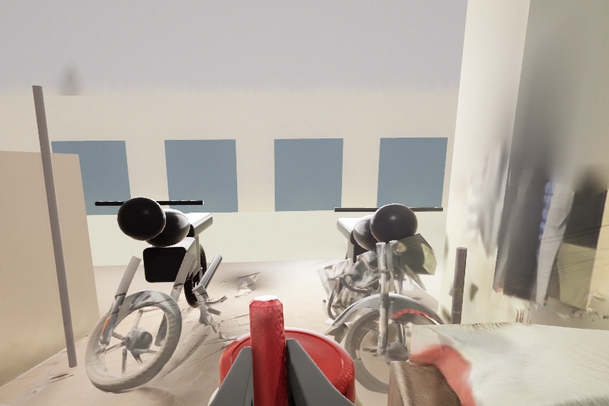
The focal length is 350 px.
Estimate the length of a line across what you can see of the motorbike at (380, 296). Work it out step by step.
Actual size ≈ 114.2 cm
Endpoints: (378, 208), (384, 393)
Apparent size = √((384 − 378)² + (393 − 208)²) = 185 px
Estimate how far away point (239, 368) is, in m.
0.092
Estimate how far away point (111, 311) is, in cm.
170.7
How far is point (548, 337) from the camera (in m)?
0.295
